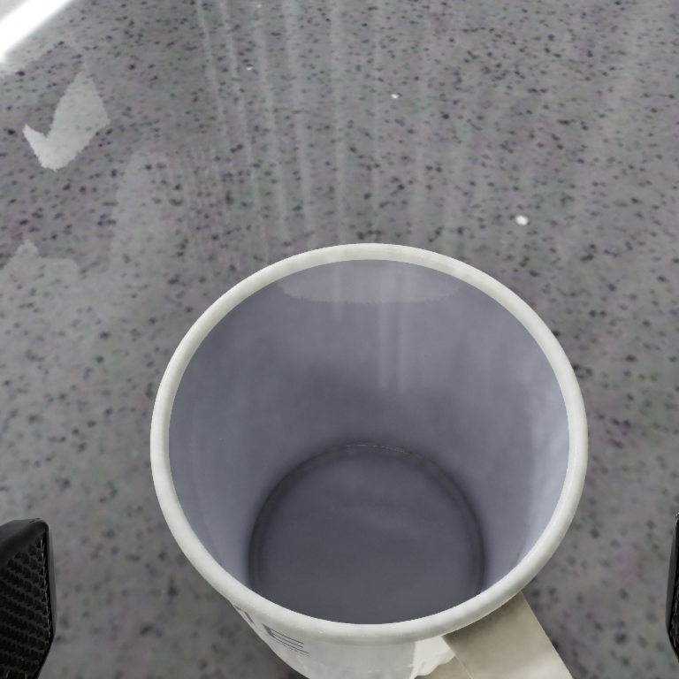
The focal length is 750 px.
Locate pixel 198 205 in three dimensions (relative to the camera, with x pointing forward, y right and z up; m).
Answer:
(0.303, -0.057, 0.054)

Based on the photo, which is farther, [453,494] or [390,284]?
[453,494]

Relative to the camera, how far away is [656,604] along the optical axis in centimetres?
21.6

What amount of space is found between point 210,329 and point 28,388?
13.3 centimetres

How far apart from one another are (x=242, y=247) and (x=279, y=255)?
15 millimetres

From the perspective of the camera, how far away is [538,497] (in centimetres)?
16.1

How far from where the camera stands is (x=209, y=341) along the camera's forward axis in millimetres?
158

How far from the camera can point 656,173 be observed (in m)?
0.306

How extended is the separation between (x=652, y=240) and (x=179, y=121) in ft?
0.665

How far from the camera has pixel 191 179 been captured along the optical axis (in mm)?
311

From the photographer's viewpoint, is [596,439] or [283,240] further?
[283,240]

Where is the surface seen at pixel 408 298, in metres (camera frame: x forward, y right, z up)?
(0.175, 0.016, 0.010)

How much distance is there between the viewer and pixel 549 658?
0.407 feet

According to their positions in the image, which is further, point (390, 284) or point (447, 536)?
point (447, 536)

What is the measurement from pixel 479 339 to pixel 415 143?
168mm

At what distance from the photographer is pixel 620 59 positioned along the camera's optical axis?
13.55 inches

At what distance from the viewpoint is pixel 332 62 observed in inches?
13.73
